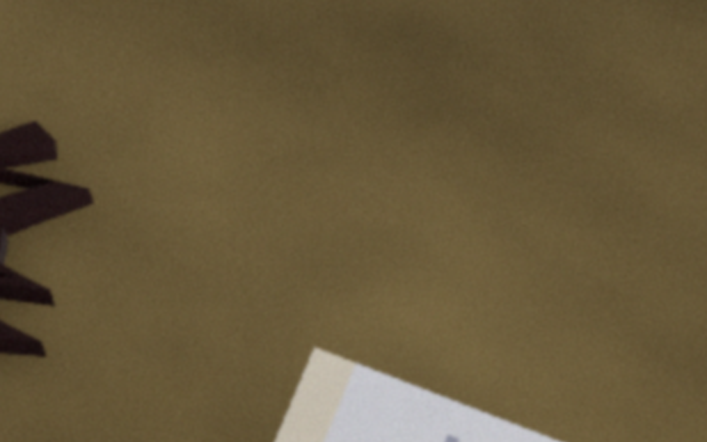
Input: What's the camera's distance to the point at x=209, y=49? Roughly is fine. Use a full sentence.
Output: The distance between the lens and the point at x=209, y=49 is 45 in.
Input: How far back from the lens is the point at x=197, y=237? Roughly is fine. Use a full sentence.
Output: From the viewpoint of this photo, the point at x=197, y=237 is 42 in away.
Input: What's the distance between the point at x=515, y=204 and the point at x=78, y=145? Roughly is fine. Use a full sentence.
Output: The estimated distance from the point at x=78, y=145 to the point at x=515, y=204 is 4 in.
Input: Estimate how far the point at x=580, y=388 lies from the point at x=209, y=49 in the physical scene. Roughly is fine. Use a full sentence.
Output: Measured point to point, the point at x=209, y=49 and the point at x=580, y=388 are 5 in apart.
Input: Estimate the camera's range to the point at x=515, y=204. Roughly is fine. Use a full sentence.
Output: The point at x=515, y=204 has a depth from the camera of 44 in.
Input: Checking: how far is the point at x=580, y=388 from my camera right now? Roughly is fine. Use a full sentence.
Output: The camera depth at the point at x=580, y=388 is 42 in.
